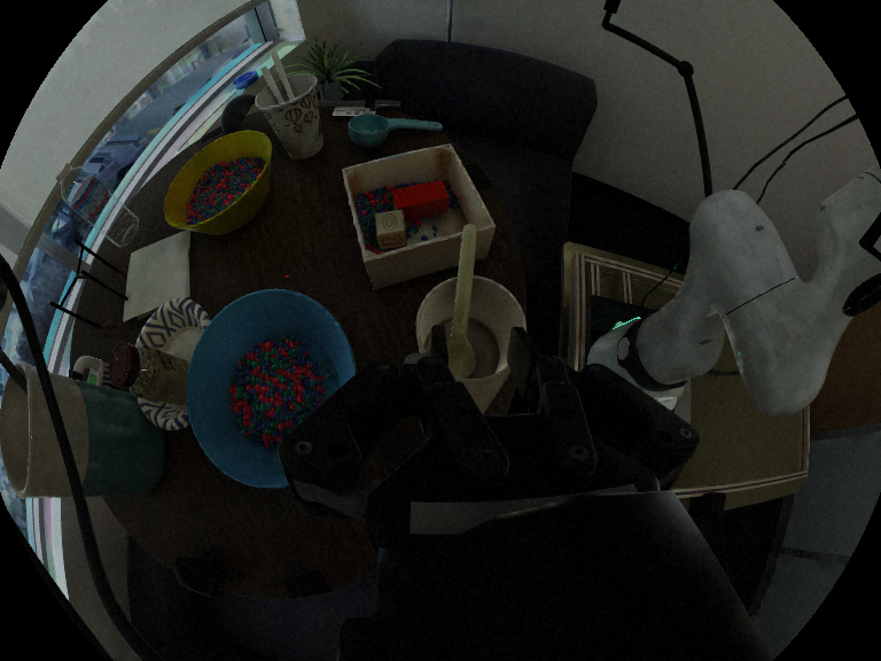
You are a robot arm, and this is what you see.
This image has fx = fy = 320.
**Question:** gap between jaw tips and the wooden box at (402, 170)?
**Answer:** 27.3 centimetres

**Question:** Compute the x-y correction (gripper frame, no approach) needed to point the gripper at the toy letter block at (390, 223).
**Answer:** 6.6 centimetres left, then 4.6 centimetres up

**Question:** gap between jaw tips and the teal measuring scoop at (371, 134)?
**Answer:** 35.4 centimetres

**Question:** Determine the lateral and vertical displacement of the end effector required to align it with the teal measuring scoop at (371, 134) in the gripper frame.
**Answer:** 10.4 centimetres left, then 16.3 centimetres up

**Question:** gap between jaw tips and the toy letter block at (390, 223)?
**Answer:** 20.3 centimetres

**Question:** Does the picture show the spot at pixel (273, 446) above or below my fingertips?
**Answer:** below

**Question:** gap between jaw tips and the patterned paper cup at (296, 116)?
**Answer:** 37.8 centimetres

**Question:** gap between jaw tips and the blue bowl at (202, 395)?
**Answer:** 26.7 centimetres

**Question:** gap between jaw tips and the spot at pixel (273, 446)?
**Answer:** 23.5 centimetres

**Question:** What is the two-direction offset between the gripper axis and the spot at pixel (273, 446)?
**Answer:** 18.2 centimetres left, then 14.0 centimetres down

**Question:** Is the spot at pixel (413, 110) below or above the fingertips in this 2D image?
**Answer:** above

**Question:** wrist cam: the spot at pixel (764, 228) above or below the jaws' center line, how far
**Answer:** 8.9 centimetres up

